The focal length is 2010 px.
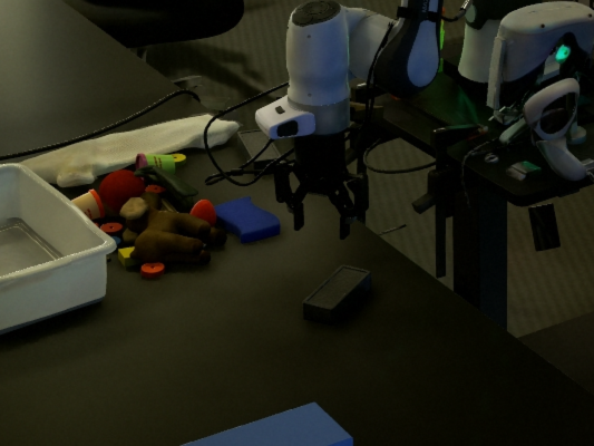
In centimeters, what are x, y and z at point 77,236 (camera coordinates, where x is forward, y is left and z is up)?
(303.1, 33.1, -2.1)

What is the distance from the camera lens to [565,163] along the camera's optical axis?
3.04m

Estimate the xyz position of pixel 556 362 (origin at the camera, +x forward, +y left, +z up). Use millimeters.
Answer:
(3722, -482, -260)

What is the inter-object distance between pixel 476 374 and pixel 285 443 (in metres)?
1.07

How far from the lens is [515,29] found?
3039 millimetres

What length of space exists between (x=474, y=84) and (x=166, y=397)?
869 mm

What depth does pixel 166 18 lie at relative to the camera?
4.83 meters

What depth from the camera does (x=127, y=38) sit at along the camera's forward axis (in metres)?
4.79

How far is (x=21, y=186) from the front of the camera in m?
3.17

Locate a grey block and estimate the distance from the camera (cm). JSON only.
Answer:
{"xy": [344, 282], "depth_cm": 293.9}

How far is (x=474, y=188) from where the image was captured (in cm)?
331.5

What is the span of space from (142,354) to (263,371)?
184 mm

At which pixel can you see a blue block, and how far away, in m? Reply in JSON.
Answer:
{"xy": [241, 220], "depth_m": 3.160}

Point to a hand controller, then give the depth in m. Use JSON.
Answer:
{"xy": [551, 129], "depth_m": 3.062}

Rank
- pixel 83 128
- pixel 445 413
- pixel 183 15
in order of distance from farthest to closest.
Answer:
pixel 183 15
pixel 83 128
pixel 445 413

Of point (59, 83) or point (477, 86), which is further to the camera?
point (59, 83)

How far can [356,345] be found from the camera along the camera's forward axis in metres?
2.83

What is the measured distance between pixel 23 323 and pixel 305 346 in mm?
416

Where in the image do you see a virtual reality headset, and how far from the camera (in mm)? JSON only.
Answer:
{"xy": [524, 60], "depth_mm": 3063}

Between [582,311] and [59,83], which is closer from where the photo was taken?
[59,83]

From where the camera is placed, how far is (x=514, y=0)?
126.22 inches

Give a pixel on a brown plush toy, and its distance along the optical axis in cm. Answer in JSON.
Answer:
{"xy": [161, 231], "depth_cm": 306.7}
